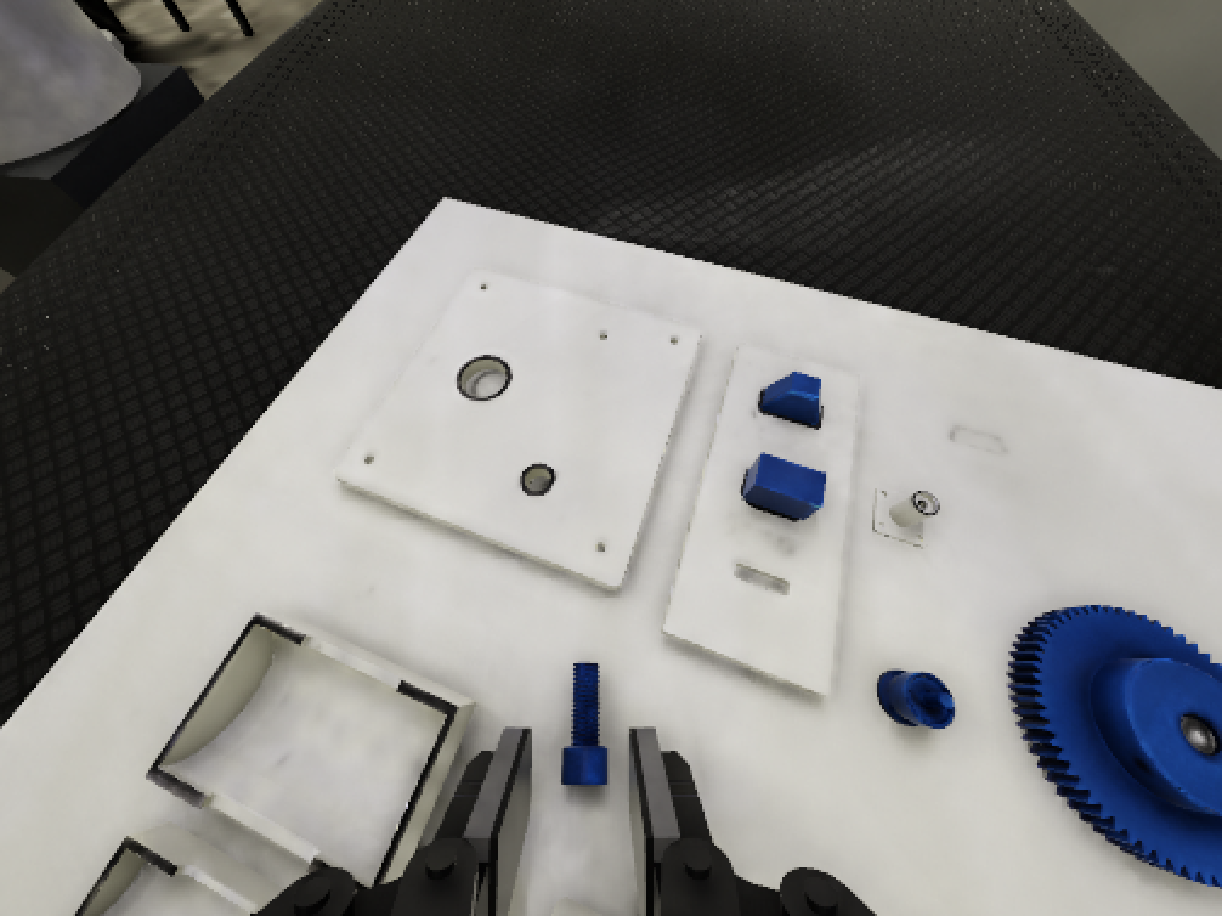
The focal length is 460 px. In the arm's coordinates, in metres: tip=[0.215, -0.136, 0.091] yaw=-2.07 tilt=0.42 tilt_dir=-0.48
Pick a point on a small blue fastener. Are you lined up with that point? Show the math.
Small blue fastener: at (593, 766)
Where the gripper would land: (579, 779)
Gap right in the picture ≈ 0.004 m
Gap up in the picture ≈ 0.002 m
Picture right, in the arm's axes = (cos(yaw), sin(yaw)) = (cos(-2.07), sin(-2.07)) = (-0.479, -0.878)
Picture up, in the arm's axes = (-sin(yaw), cos(yaw)) = (0.878, -0.479)
Move = gap right × picture right + gap up × picture up = 0.004 × (-0.479, -0.878) + 0.002 × (0.878, -0.479) = (0.000, -0.004) m
Target = tip + move = (0.215, -0.136) + (0.000, -0.004) = (0.215, -0.140) m
Length of the move = √(0.000² + (-0.004)²) = 0.004 m
Lined up (within 0.02 m)? 0.004 < 0.02, so yes
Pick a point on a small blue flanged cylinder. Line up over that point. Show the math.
Small blue flanged cylinder: at (929, 703)
Where the gripper would land: (579, 779)
Gap right in the picture ≈ 0.094 m
Gap up in the picture ≈ 0.016 m
Picture right, in the arm's axes = (cos(yaw), sin(yaw)) = (cos(-2.07), sin(-2.07)) = (-0.479, -0.878)
Picture up, in the arm's axes = (-sin(yaw), cos(yaw)) = (0.878, -0.479)
Move = gap right × picture right + gap up × picture up = 0.094 × (-0.479, -0.878) + 0.016 × (0.878, -0.479) = (-0.031, -0.090) m
Target = tip + move = (0.215, -0.136) + (-0.031, -0.090) = (0.184, -0.226) m
Length of the move = √((-0.031)² + (-0.090)²) = 0.095 m
Lined up to begin with (within 0.02 m)? 0.095 ≥ 0.02, so no
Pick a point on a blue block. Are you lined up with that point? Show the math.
Blue block: at (793, 494)
Where the gripper would land: (579, 779)
Gap right in the picture ≈ 0.066 m
Gap up in the picture ≈ 0.071 m
Picture right, in the arm's axes = (cos(yaw), sin(yaw)) = (cos(-2.07), sin(-2.07)) = (-0.479, -0.878)
Picture up, in the arm's axes = (-sin(yaw), cos(yaw)) = (0.878, -0.479)
Move = gap right × picture right + gap up × picture up = 0.066 × (-0.479, -0.878) + 0.071 × (0.878, -0.479) = (0.031, -0.092) m
Target = tip + move = (0.215, -0.136) + (0.031, -0.092) = (0.246, -0.228) m
Length of the move = √(0.031² + (-0.092)²) = 0.097 m
Lined up (within 0.02 m)? 0.097 ≥ 0.02, so no
